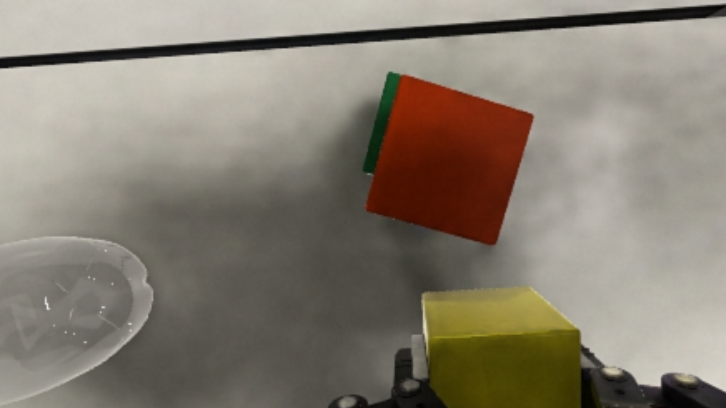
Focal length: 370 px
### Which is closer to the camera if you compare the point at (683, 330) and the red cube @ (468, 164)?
The red cube @ (468, 164) is closest.

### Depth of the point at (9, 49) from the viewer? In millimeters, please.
About 248 millimetres from the camera.

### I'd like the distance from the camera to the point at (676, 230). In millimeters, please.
That's 211 millimetres.

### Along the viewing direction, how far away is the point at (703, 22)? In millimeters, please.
Roughly 204 millimetres from the viewpoint.

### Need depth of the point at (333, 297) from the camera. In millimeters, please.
236 millimetres or so.

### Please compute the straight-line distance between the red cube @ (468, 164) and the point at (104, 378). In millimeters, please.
Straight line: 263 millimetres.

